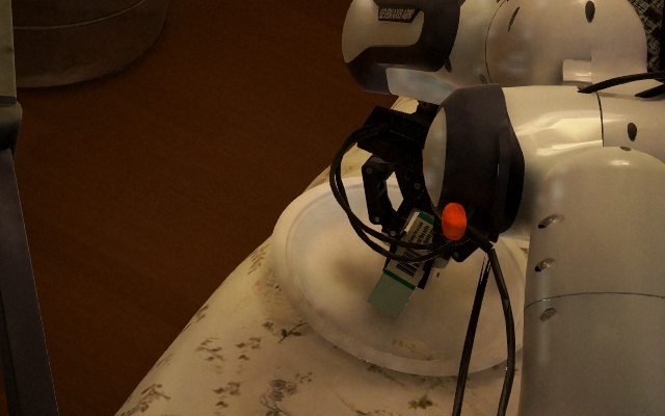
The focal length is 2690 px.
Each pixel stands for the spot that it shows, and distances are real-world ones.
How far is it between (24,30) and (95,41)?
114 mm

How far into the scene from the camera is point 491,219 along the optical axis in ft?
5.803

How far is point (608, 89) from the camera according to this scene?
1821 millimetres

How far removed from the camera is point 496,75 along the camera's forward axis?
1.926 meters

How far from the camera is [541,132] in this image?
1775 millimetres

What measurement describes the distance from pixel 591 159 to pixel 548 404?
0.529 ft

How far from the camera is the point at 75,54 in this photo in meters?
3.767

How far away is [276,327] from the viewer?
2.416m

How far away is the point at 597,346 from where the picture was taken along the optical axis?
166.1cm

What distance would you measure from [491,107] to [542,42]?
8.8 centimetres

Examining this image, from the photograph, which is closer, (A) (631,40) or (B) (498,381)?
(A) (631,40)

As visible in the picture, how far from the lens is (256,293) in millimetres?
2463

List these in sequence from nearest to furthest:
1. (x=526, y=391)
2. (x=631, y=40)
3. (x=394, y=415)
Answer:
(x=526, y=391), (x=631, y=40), (x=394, y=415)

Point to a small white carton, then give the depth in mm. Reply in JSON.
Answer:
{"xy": [400, 274], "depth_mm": 2394}

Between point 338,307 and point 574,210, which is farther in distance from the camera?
point 338,307

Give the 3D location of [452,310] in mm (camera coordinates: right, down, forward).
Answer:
(110, 94, 2463)

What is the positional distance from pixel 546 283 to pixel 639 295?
2.40 inches

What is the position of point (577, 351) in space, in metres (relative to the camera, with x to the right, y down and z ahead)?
(0.151, 0.088, 1.664)
